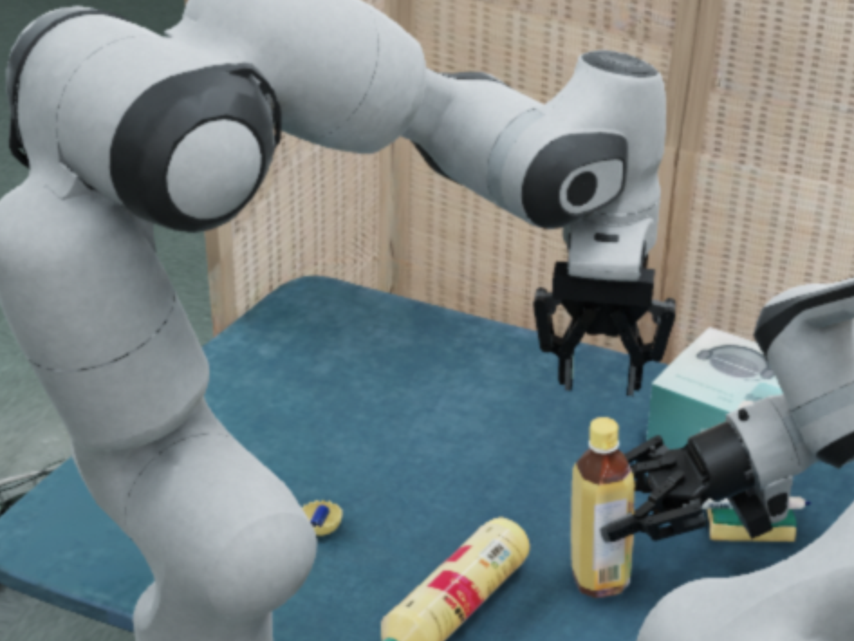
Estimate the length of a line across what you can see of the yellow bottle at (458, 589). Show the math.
Physical span ≈ 5.7 cm
Opposite edges: (438, 569), (477, 608)
Span in the image = sqrt((477 - 438)^2 + (608 - 569)^2) = 55 px
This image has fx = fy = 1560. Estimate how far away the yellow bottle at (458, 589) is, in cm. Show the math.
Distance = focal length * physical span / span in the image = 1560 * 5.7 / 55 = 161.7 cm
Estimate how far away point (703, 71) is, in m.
2.11
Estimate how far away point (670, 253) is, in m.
2.26
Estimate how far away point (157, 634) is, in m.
1.23
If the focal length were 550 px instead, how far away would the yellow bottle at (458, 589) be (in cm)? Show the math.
Distance = focal length * physical span / span in the image = 550 * 5.7 / 55 = 57.0 cm
